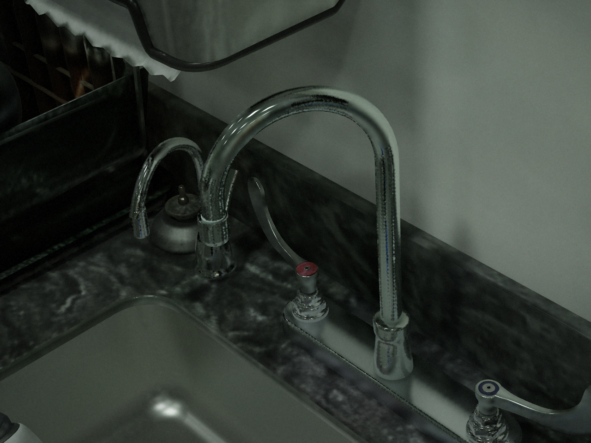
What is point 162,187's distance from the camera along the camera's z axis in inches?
46.60

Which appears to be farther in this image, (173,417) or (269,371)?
(173,417)

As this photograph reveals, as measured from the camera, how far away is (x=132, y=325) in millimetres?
1092

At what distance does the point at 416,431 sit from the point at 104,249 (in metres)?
0.390

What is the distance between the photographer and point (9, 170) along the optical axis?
1.065 m

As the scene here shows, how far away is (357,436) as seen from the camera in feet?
2.994

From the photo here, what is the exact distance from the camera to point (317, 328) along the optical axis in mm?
991

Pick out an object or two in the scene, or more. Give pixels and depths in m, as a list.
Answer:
- faucet handle [303,272]: 0.978 m
- faucet spout [237,130]: 0.761 m

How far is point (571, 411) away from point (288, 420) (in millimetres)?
279

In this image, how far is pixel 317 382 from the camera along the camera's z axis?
96.5 cm

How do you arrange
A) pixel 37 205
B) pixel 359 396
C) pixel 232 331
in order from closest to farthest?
pixel 359 396
pixel 232 331
pixel 37 205

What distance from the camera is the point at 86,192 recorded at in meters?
1.141

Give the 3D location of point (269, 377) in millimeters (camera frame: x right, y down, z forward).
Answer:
(-22, 134, 982)

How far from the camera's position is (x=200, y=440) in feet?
3.647

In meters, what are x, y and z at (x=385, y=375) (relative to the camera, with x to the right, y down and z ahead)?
(0.073, 0.126, 0.933)

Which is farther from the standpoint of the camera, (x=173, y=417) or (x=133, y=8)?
(x=173, y=417)

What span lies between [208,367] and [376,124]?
0.377m

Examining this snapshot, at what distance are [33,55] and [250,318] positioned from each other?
430mm
